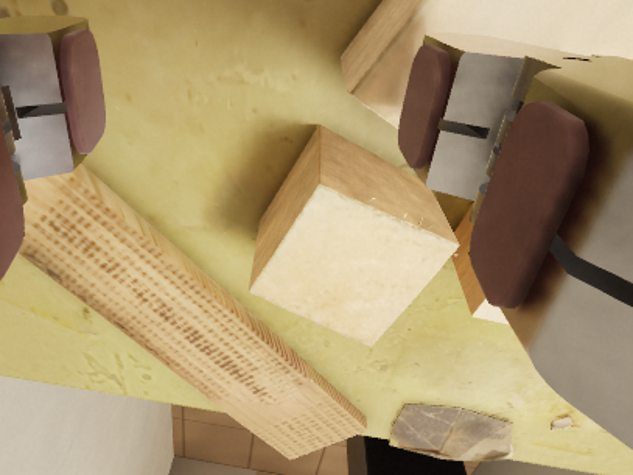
Give the depth of the light wooden block at (x=361, y=265) relative to the camera. Tell me briefly. That's 226mm.
How far is it from the brown ribbed wooden board at (x=202, y=351) over to the light wooden block at (x=361, y=265)? Tell me briefly. Looks like 187mm.
I want to know how far the brown ribbed wooden board at (x=202, y=351) is from the camera. Tell me briefly. The camera is 350mm from the brown ribbed wooden board at (x=202, y=351).
Looking at this photo, what's the depth of point (x=114, y=89)? Tell me briefly. 253mm.
What's the distance from my viewpoint to the grey-brown sandpaper at (x=473, y=436)? Tell me briefly. It's roughly 423mm from the lens.
